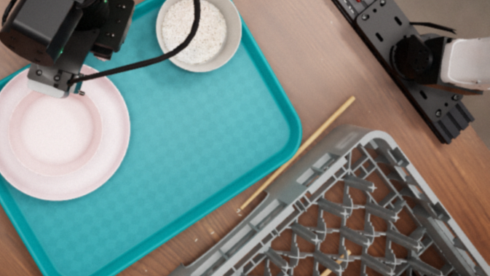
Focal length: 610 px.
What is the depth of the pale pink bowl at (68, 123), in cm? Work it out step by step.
True size ≈ 12.0 cm
Edges: (7, 134), (103, 132)
Apparent size = √((103 - 7)² + (134 - 132)²) = 96 px
Depth = focal length · true size / apparent size = 610 · 12.0 / 96 = 76.2 cm
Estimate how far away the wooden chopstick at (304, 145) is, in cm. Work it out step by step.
True size ≈ 23.8 cm
Edges: (241, 209), (353, 96)
Apparent size = √((353 - 241)² + (209 - 96)²) = 159 px
Depth = focal length · true size / apparent size = 610 · 23.8 / 159 = 91.3 cm
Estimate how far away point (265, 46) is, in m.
0.903
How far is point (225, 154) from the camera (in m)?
0.872
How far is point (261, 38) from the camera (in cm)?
90.3
